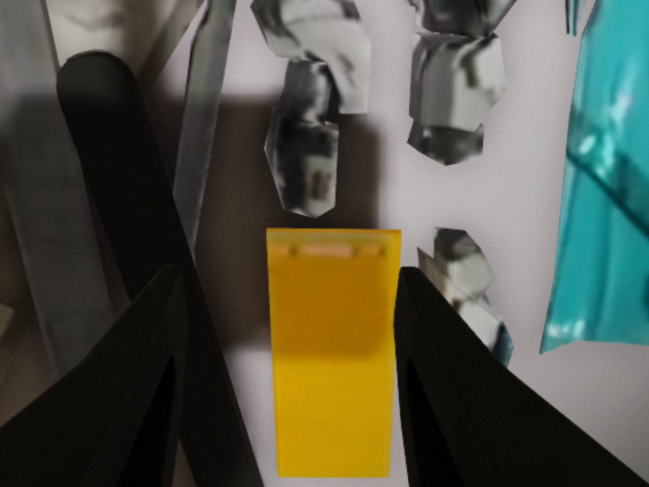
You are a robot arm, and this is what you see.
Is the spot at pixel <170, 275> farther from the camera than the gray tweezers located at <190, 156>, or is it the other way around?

The gray tweezers located at <190, 156>.

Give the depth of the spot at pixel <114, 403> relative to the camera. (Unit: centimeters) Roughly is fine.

9cm.

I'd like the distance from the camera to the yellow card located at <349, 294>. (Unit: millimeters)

214mm.

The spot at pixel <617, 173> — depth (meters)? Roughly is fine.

0.20m.

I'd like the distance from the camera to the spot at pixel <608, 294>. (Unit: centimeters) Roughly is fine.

22cm.

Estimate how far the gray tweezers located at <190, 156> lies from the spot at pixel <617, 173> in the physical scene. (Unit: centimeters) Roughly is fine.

11cm.

